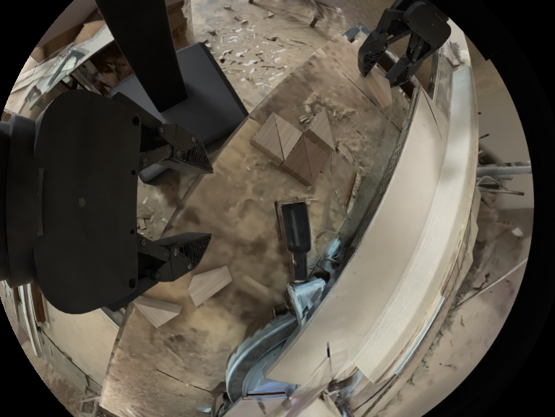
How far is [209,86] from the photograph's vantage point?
76.7 cm

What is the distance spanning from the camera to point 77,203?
40 mm

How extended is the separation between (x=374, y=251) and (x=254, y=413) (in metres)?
0.315

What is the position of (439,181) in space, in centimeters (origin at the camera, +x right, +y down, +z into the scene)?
(29.1, -4.9, 27.6)

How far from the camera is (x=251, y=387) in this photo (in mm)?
214

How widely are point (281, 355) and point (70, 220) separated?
10.31 inches

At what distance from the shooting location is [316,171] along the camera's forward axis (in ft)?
0.881

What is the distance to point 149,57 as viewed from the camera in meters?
0.384

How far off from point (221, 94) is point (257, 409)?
103.7cm

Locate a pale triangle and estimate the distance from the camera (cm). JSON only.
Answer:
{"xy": [163, 310], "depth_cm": 21.7}

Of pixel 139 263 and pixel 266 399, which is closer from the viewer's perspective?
pixel 139 263

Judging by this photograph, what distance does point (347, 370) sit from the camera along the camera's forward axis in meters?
0.259

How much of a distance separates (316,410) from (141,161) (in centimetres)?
38.7

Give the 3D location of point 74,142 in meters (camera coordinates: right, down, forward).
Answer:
(-0.062, -0.020, 0.036)

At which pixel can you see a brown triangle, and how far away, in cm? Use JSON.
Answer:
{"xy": [293, 168], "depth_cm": 26.0}

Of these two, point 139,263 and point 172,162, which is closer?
point 139,263

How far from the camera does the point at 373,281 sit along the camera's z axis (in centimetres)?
23.5

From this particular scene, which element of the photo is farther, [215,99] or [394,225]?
[215,99]

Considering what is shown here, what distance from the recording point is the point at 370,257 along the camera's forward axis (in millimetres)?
231
